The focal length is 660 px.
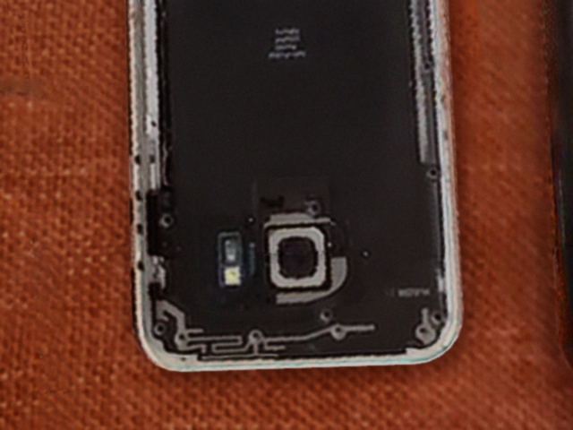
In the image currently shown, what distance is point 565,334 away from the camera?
0.472 feet

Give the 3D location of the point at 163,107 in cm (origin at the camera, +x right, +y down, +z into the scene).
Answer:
(-2.7, -2.4, 14.6)

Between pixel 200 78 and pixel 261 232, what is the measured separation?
3.7 cm

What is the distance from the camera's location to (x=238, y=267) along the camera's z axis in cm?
14.4

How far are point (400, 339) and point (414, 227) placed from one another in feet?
0.079

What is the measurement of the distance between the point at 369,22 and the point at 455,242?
0.052m

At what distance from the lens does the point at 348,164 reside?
0.475ft

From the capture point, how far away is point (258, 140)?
0.477 ft

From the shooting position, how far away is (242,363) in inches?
5.56

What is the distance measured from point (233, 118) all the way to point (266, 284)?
0.037m

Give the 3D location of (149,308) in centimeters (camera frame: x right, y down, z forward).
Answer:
(-2.9, 2.0, 14.3)

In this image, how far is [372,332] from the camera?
142mm

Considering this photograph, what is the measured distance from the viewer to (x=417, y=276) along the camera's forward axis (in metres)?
0.143

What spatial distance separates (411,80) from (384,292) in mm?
47

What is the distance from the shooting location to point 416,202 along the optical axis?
0.473 ft

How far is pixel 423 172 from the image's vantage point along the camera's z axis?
0.145 m

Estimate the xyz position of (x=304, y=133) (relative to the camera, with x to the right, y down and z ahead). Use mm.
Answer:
(4, -18, 145)
